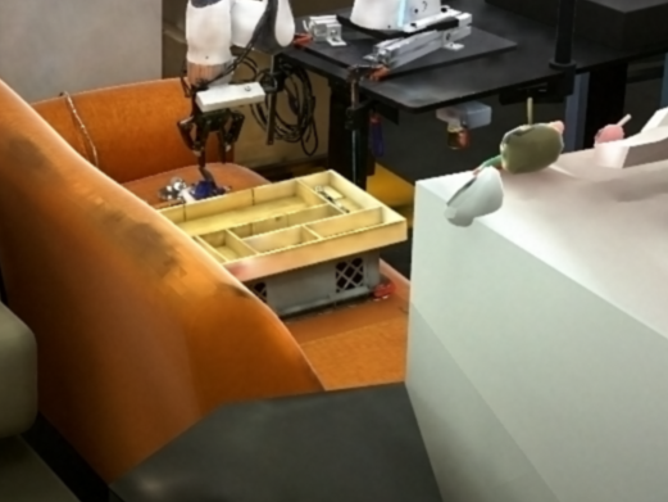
Prompt: I want the depth gap: how far behind the spot at [9, 498] is the spot at [646, 19], in m? Tell me briefly.
Response: About 1.09 metres further away.

Prompt: Are the camera and the spot at [39, 417] more than 6 metres apart? Reply YES or NO.
Response: NO

Prompt: At what distance from the camera does the spot at [477, 321] appear, in m? Tell me briefly.
Response: 2.91 metres.

